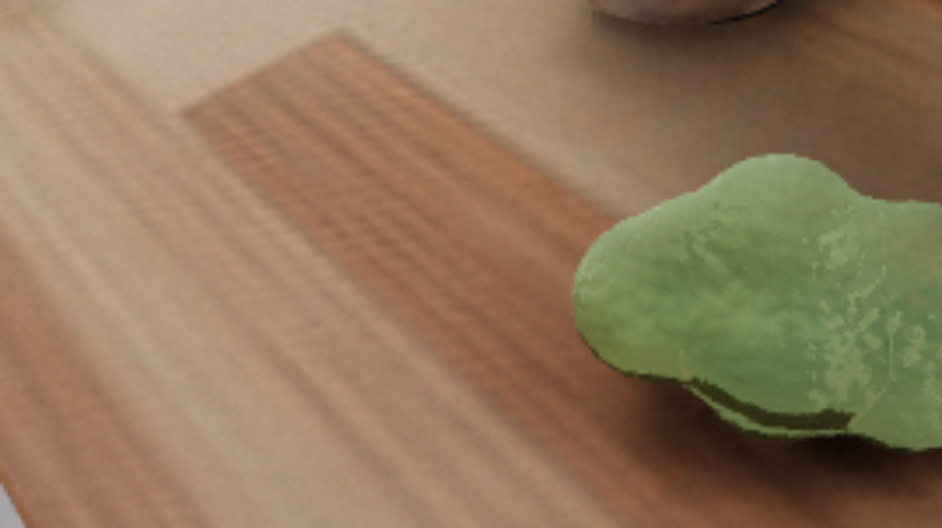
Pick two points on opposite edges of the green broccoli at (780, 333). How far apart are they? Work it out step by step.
True size ~ 2.6 cm
Edges: (745, 432), (837, 174)
Apparent size = sqrt((837 - 745)**2 + (432 - 174)**2) = 274 px
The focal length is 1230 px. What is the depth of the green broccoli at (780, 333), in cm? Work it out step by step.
Depth = focal length * true size / apparent size = 1230 * 2.6 / 274 = 11.7 cm
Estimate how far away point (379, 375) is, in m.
0.142
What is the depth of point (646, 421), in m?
0.130
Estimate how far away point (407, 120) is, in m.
0.179
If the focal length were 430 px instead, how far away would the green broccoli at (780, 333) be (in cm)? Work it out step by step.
Depth = focal length * true size / apparent size = 430 * 2.6 / 274 = 4.1 cm
